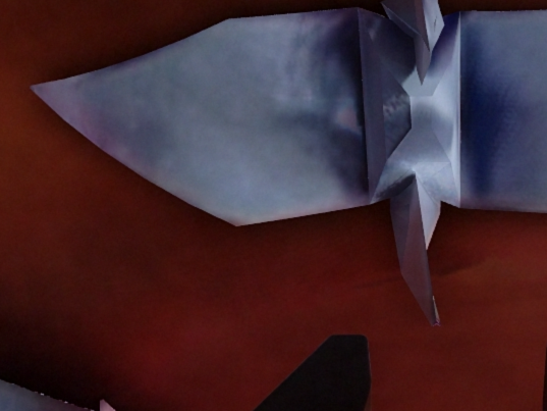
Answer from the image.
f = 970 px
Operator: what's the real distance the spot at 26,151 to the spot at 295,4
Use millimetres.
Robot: 59 mm
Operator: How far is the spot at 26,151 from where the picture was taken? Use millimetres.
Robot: 188 mm
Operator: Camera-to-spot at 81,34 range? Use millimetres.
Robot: 182 mm
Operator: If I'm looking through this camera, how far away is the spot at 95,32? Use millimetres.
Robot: 182 mm
